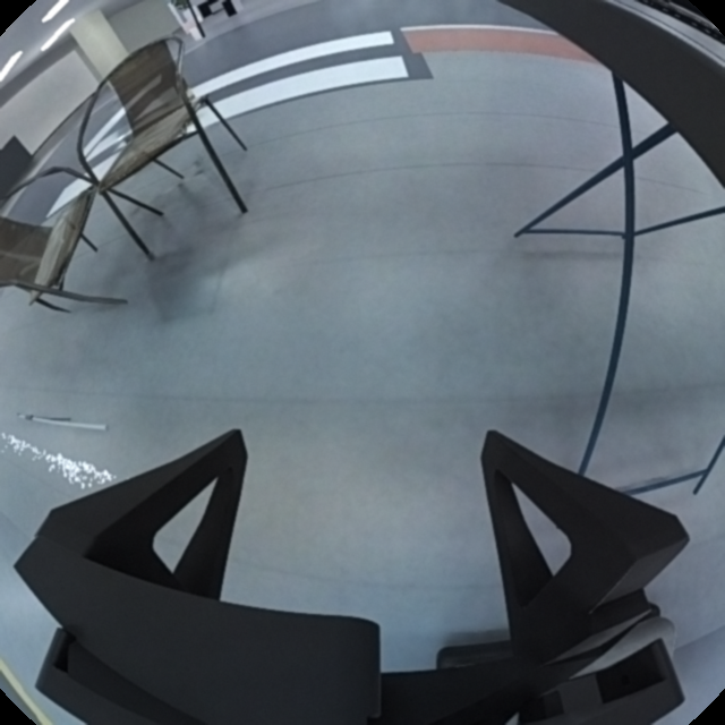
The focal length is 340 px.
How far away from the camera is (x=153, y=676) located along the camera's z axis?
0.082 ft

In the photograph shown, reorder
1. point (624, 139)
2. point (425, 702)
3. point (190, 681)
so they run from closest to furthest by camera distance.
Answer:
point (190, 681) < point (425, 702) < point (624, 139)

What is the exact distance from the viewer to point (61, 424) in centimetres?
95.7

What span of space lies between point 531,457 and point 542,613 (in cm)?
4.5

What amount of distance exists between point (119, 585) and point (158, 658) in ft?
0.05

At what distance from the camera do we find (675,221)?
50.3 centimetres

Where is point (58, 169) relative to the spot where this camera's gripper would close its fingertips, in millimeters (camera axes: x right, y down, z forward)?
(-1229, -811, 675)

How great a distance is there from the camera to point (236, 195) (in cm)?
104.1

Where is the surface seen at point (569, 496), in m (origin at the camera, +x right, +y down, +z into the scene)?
(0.046, 0.030, 0.061)

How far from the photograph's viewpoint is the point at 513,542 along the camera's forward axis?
89mm

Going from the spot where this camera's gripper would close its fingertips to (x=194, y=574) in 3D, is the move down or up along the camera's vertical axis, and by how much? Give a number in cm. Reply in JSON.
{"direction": "down", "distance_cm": 3.7}

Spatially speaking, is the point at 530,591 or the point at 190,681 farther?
the point at 530,591

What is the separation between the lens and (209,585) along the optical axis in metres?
0.08

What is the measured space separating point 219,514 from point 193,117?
1.18 metres

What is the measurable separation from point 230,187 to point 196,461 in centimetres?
120.4

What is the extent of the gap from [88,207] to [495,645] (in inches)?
71.37

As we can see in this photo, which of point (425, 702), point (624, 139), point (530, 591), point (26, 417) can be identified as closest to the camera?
point (425, 702)

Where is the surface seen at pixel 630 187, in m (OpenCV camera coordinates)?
(0.315, -0.206, 0.268)

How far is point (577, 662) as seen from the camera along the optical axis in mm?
51

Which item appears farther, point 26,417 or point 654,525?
point 26,417

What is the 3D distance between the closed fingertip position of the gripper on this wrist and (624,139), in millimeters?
437

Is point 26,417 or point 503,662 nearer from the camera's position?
point 503,662

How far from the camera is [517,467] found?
8.8 centimetres

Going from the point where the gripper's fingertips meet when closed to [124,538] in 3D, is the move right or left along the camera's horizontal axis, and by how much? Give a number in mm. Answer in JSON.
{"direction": "left", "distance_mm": 49}

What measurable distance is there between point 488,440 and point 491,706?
0.09 metres

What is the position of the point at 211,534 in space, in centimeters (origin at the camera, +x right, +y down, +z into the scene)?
(-4.9, 5.6, 9.2)

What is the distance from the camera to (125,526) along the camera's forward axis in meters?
0.05
